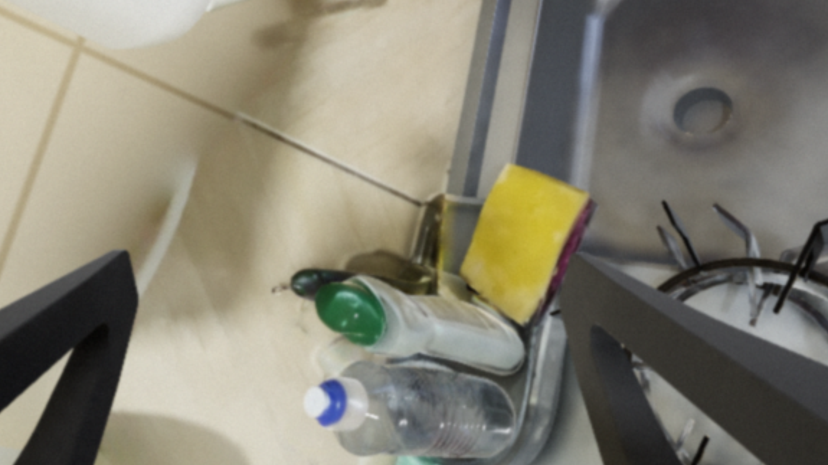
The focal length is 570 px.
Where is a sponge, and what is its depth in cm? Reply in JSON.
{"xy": [530, 233], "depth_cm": 47.9}
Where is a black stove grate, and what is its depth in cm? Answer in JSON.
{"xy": [812, 246], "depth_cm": 32.3}
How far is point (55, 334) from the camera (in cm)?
8.6
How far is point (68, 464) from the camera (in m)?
0.091
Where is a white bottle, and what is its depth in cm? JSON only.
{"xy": [429, 326], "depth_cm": 38.7}
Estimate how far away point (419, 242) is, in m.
0.580
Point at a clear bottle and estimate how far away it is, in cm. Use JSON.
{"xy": [425, 423], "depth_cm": 38.6}
